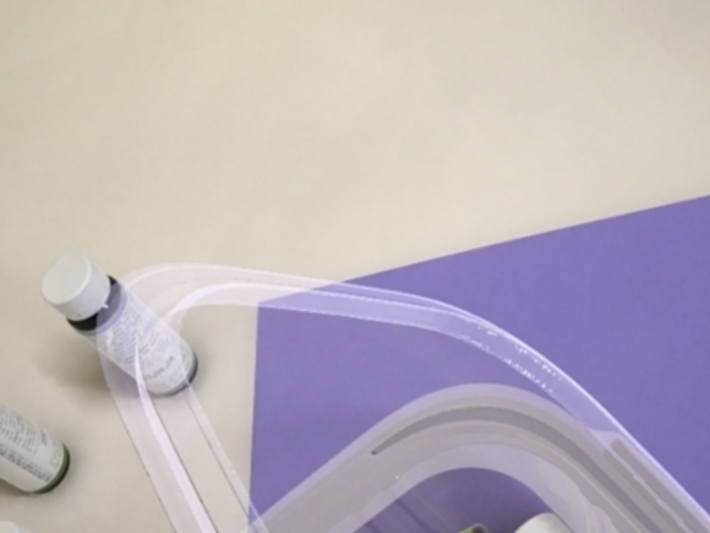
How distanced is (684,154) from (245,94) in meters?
0.213

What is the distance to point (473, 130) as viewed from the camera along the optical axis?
46.6 centimetres

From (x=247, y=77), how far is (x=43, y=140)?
0.382 feet

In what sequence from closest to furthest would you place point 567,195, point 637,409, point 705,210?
point 637,409 < point 705,210 < point 567,195

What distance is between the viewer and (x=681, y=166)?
418mm

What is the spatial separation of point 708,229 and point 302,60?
0.712 ft

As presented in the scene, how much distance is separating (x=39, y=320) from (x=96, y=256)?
0.124 ft

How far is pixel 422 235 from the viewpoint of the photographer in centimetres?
44.8

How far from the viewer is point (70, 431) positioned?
46.6 centimetres

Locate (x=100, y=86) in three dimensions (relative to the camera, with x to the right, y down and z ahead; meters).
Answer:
(-0.131, -0.093, 0.577)

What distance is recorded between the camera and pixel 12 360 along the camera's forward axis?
50.0 cm

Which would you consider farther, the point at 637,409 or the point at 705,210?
the point at 705,210

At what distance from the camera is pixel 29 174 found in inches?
22.14

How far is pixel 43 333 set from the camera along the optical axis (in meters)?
0.502

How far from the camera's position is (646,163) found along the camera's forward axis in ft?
1.392

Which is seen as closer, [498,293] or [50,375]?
[498,293]

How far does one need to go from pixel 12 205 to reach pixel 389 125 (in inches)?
7.86

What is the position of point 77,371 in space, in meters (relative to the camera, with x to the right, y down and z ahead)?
(-0.119, 0.045, 0.482)

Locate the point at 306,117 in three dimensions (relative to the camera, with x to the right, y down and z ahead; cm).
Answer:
(-2.2, -6.8, 50.8)

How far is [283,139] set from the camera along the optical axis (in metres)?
0.506

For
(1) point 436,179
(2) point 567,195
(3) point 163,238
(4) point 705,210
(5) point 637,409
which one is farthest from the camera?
(3) point 163,238

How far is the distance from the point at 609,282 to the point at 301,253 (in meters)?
0.132
